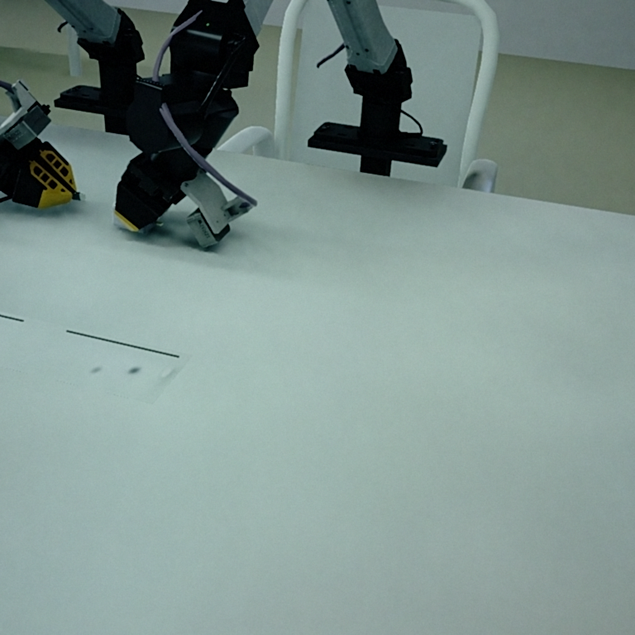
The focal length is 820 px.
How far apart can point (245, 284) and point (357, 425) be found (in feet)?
0.873

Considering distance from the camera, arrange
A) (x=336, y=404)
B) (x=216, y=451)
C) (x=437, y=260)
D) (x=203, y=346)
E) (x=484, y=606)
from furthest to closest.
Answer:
(x=437, y=260), (x=203, y=346), (x=336, y=404), (x=216, y=451), (x=484, y=606)

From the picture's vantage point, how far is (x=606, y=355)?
0.820 m

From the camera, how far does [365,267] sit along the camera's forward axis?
95.8 centimetres

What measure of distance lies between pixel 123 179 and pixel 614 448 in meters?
0.595

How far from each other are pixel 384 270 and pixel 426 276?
1.92 inches

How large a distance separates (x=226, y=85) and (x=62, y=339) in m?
0.313

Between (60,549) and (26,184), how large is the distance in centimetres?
56.0

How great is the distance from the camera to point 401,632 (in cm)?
52.3

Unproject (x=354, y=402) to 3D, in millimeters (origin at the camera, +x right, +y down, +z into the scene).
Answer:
(33, 75, 731)

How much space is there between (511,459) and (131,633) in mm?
329

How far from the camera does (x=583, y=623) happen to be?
536 millimetres

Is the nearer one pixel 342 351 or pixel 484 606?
pixel 484 606

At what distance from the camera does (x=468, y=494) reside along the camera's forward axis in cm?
63.6

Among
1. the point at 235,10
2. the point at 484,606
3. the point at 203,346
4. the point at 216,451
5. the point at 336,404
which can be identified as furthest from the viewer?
the point at 235,10

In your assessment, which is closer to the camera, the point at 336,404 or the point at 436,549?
the point at 436,549

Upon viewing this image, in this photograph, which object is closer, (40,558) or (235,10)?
(40,558)

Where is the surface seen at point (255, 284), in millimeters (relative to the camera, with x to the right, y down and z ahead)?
(-68, -36, 908)

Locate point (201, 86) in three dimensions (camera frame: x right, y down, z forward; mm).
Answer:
(-120, -238, 850)

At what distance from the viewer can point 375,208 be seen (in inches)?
43.70

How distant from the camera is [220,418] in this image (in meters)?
0.700

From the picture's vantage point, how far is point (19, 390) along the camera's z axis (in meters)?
0.719

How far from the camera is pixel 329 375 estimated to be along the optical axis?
2.508 ft
